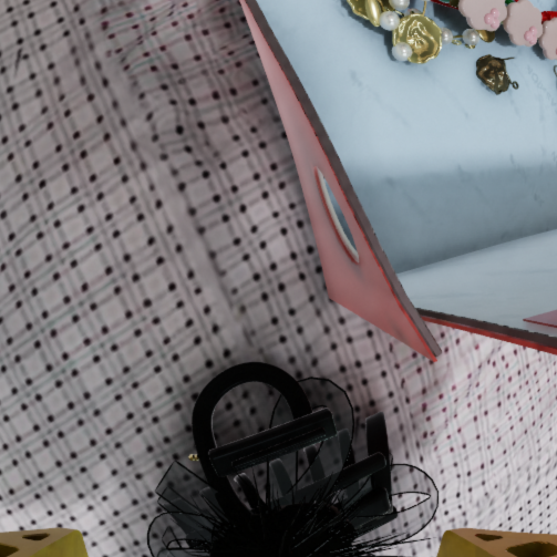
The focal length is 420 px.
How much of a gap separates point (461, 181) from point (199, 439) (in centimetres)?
11.4

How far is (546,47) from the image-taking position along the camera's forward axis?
0.124m

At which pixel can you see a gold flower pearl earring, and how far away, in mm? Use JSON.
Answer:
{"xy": [418, 34], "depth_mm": 113}

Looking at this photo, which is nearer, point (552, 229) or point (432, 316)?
point (432, 316)

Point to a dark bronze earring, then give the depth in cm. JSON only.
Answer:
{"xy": [494, 79], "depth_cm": 12.4}

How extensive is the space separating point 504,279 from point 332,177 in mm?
47

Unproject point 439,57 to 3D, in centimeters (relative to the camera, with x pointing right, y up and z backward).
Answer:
(5.4, 7.7, -12.3)

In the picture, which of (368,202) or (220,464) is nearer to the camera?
(220,464)

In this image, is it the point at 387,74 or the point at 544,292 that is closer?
the point at 544,292

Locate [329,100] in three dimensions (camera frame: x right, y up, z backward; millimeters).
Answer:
(15, 53, -115)

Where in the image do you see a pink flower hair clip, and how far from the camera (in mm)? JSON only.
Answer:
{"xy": [487, 2], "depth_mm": 106}

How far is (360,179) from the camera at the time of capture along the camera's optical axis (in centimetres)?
11.9

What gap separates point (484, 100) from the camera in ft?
0.420

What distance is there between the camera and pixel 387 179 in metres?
0.121

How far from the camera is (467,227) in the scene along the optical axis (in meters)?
0.130

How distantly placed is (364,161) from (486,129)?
0.052m

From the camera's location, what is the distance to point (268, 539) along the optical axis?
0.293ft

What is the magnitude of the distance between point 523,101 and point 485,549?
0.150 metres

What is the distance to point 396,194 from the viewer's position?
0.401 feet

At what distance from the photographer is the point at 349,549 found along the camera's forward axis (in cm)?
9.7
